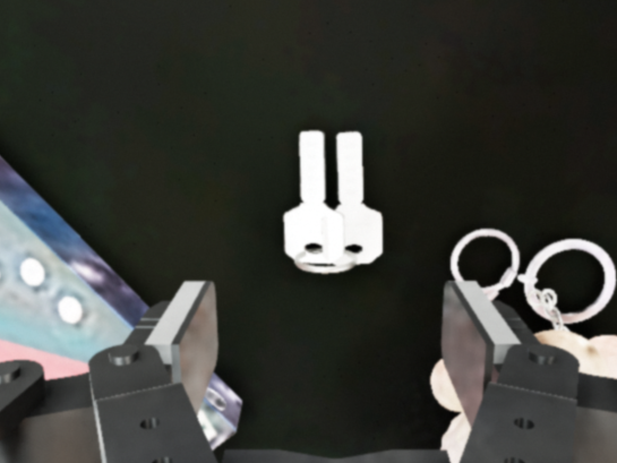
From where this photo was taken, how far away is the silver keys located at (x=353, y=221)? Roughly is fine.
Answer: It's roughly 19 centimeters from the lens.
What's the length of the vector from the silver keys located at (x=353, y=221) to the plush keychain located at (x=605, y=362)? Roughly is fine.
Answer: Estimated: 9 centimeters.
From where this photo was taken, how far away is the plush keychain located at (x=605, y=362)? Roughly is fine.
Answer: Depth: 18 centimeters.
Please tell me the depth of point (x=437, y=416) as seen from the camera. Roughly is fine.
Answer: Roughly 22 centimeters from the viewpoint.
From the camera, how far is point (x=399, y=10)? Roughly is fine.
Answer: Somewhere near 18 centimeters.
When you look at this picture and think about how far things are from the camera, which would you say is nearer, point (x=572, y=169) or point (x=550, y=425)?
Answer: Should be point (x=550, y=425).
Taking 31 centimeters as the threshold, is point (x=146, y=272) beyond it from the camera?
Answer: No
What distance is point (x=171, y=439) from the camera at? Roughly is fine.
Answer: Point (x=171, y=439) sits about 8 centimeters away.
